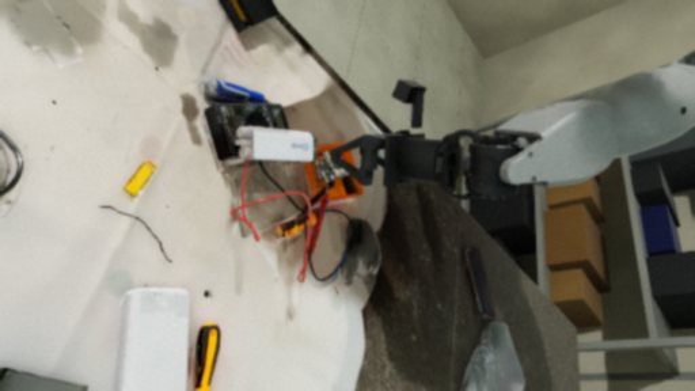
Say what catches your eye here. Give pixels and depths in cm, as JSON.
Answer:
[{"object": "yellow black screwdriver", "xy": [211, 352], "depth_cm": 51.4}, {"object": "blue screwdriver", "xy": [235, 90], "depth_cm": 62.9}, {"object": "white power bank", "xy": [163, 334], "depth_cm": 48.4}]

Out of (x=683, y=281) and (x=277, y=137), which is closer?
(x=277, y=137)

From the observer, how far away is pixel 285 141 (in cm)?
63.6

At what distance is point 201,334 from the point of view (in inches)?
20.45

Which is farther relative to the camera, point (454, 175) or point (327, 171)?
point (327, 171)

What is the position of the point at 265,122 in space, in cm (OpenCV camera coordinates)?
(-10.4, -9.2, 64.2)

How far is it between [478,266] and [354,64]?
1.48 m

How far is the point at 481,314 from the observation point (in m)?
1.06

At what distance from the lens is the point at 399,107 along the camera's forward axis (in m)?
2.60

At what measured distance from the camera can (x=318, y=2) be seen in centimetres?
222.3

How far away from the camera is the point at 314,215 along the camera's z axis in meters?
0.70

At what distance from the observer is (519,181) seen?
0.58 meters

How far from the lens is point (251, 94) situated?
25.76 inches

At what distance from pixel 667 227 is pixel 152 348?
2.20m

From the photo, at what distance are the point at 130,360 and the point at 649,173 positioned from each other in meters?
2.29

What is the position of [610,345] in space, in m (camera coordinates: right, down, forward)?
(0.982, 0.561, 1.889)

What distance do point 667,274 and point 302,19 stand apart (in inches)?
69.25

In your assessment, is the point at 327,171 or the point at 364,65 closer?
the point at 327,171
